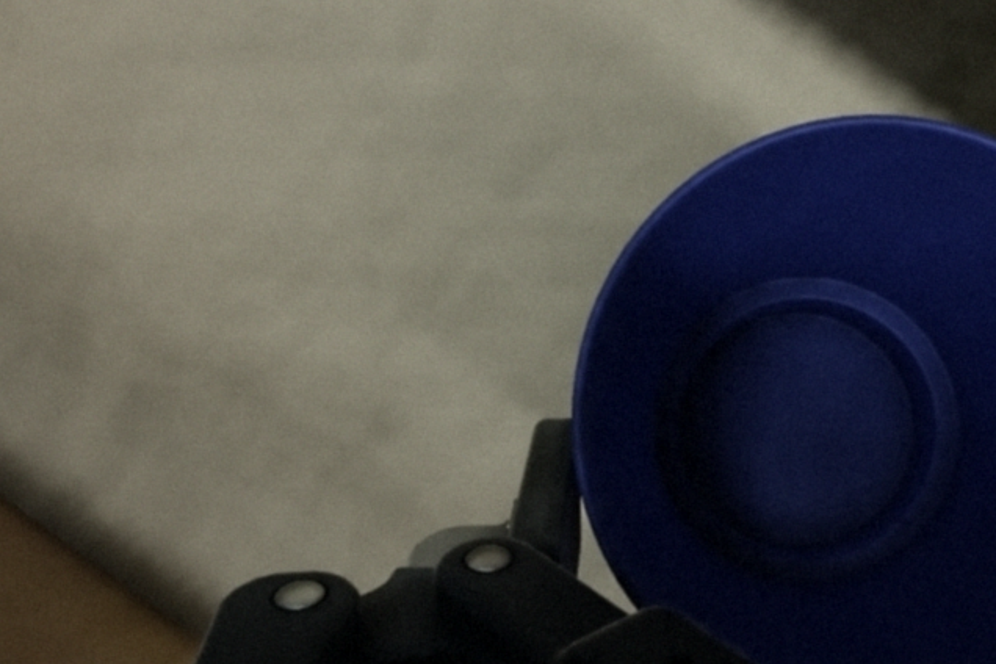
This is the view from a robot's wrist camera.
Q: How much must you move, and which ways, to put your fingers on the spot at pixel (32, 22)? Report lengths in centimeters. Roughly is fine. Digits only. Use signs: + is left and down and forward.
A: (18, -6, 11)
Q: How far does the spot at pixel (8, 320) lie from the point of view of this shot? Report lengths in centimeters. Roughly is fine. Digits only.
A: 25
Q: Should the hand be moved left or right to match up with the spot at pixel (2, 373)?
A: left
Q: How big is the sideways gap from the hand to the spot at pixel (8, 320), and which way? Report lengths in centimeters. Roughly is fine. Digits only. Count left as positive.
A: 18
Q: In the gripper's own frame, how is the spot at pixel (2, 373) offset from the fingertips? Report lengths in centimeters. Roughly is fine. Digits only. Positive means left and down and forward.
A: (18, 2, 7)
